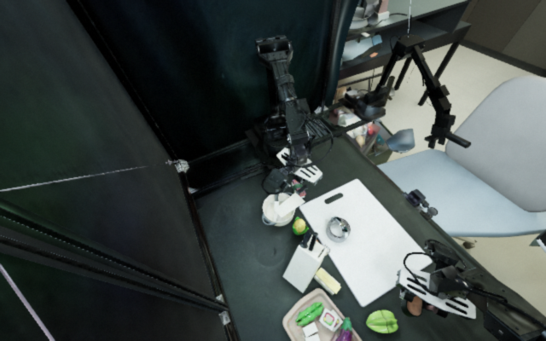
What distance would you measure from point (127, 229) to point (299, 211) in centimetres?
58.6

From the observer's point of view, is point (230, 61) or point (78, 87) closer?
point (78, 87)

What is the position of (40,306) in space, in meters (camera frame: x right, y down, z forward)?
(-0.165, 0.097, 0.152)

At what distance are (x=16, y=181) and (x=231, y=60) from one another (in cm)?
78.1

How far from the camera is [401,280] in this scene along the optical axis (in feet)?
1.626

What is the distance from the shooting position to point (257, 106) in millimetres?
1020

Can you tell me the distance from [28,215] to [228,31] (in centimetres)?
74.1

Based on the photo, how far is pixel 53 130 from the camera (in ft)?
0.813

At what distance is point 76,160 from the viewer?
0.869 feet

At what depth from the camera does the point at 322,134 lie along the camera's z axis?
3.433ft

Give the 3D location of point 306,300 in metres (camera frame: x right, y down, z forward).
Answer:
(0.098, 0.378, 0.622)

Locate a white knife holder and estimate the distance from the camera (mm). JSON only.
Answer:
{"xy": [303, 262], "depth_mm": 597}

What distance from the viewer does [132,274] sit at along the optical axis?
0.234 m

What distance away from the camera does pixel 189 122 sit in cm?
83.3

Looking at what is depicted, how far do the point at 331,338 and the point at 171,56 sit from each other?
92.0 centimetres

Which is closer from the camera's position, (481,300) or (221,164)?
(481,300)

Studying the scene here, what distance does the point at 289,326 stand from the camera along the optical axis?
596 millimetres

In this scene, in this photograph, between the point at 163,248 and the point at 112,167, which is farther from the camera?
the point at 163,248
